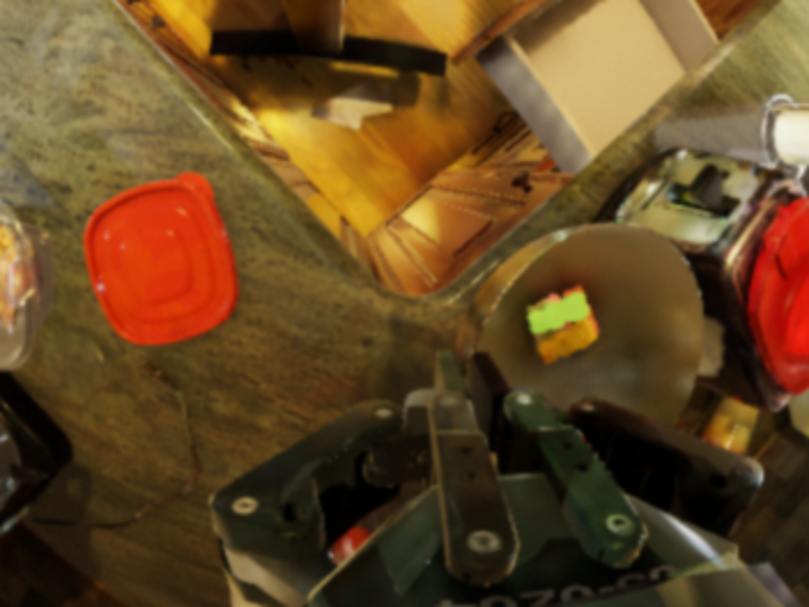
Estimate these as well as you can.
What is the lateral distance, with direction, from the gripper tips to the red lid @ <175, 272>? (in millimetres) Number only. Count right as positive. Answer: -229
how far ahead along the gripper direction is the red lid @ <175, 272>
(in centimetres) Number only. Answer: 24.2
